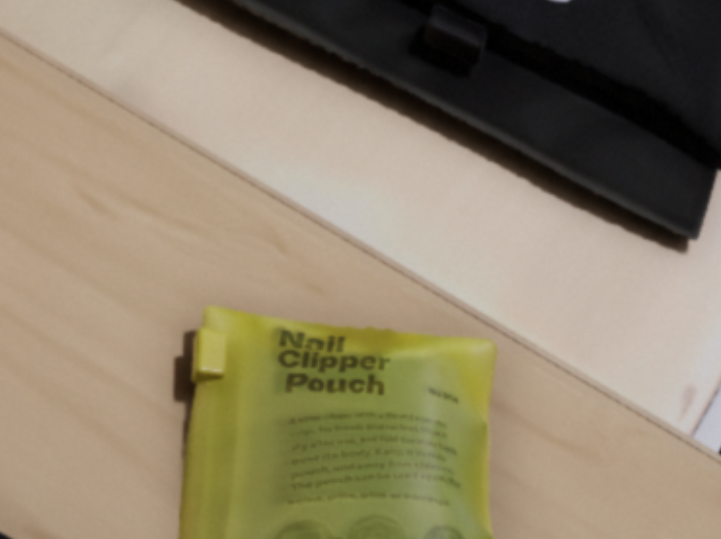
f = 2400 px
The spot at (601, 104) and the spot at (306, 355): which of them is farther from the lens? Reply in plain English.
I think the spot at (601, 104).
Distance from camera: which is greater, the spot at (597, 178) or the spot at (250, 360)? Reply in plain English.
The spot at (597, 178), it's more distant.
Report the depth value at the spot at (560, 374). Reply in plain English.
About 510mm from the camera.
